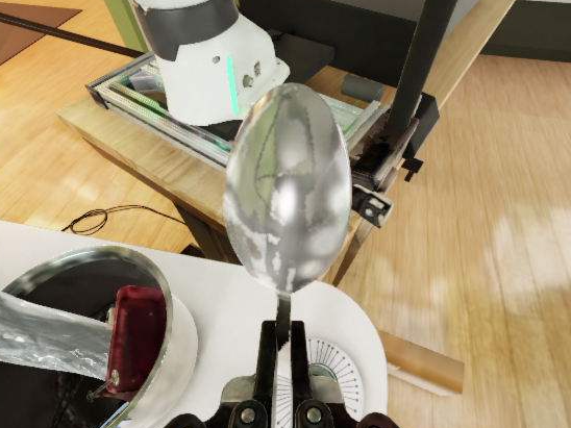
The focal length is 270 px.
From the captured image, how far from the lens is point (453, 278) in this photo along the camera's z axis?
1.098 meters

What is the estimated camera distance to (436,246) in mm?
1196

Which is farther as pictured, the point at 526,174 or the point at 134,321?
the point at 526,174

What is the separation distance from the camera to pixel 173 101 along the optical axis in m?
0.429

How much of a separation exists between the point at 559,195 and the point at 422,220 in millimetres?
723

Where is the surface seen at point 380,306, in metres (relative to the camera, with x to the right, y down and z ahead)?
(0.381, 0.380, 1.036)

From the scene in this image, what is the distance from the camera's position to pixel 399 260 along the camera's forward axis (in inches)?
45.58

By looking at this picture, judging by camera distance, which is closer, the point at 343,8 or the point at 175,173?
the point at 175,173

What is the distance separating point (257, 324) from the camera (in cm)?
31.1

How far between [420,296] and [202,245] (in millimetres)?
887

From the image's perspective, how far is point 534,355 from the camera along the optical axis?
0.906 meters

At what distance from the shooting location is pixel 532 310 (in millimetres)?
1004

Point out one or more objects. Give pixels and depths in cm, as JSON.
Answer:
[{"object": "teaspoon", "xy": [290, 236], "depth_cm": 6.1}, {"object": "brown carton", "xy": [444, 369], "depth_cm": 76.8}]

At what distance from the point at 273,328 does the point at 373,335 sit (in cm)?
23.3

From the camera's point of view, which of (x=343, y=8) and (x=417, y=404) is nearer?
(x=343, y=8)

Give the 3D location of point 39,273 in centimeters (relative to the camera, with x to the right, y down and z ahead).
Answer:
(-23.2, 5.9, 25.1)

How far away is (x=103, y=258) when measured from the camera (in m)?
0.268

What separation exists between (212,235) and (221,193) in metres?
0.174
